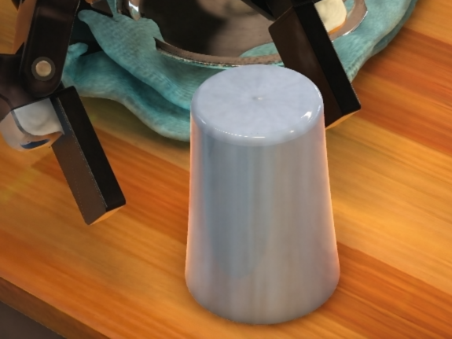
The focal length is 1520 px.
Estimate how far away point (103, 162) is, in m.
0.429
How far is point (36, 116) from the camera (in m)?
0.428
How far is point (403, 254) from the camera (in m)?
0.485
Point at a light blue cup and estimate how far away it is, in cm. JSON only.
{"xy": [273, 197], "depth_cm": 43.6}
